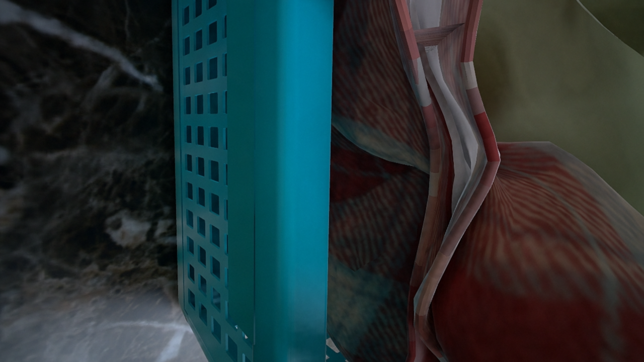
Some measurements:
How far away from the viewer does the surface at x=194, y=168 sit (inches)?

6.0 in

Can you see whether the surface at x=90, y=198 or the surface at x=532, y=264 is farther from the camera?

the surface at x=90, y=198

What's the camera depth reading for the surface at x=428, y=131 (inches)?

3.2 in

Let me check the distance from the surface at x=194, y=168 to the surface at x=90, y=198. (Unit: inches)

1.5 in

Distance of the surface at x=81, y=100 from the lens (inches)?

5.9 in

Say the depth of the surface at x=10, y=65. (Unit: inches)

5.2 in

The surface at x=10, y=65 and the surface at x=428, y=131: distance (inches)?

5.0 in

